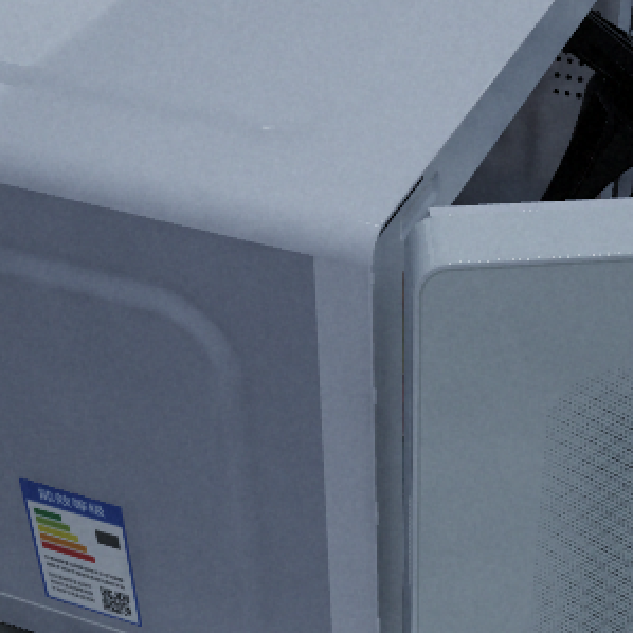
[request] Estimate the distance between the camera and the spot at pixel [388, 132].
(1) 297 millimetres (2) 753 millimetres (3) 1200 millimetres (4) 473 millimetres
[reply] 4
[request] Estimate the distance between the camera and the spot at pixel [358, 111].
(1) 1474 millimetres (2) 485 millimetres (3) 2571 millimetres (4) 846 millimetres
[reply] 2
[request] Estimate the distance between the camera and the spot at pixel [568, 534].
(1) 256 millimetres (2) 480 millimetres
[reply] 2
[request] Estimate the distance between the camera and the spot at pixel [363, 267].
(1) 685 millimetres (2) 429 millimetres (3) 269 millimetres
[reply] 2
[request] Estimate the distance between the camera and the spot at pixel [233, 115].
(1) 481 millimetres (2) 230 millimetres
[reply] 1
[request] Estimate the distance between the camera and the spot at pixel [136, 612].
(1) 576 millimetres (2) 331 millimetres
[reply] 1
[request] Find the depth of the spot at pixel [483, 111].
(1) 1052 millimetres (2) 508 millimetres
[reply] 2
